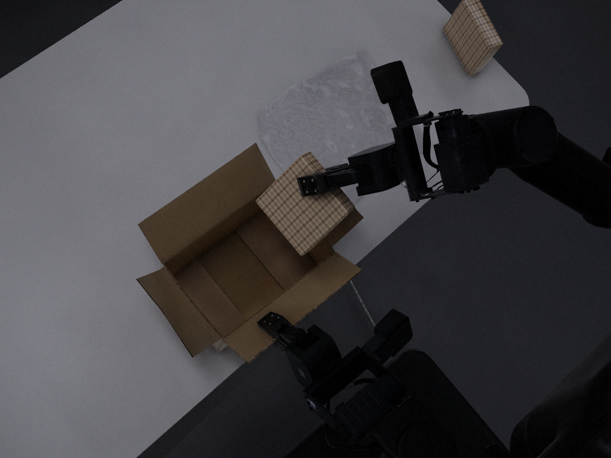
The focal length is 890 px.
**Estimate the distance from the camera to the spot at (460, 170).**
1.07m

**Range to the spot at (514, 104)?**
1.61m

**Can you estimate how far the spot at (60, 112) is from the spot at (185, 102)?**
0.20m

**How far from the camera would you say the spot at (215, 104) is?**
1.49m

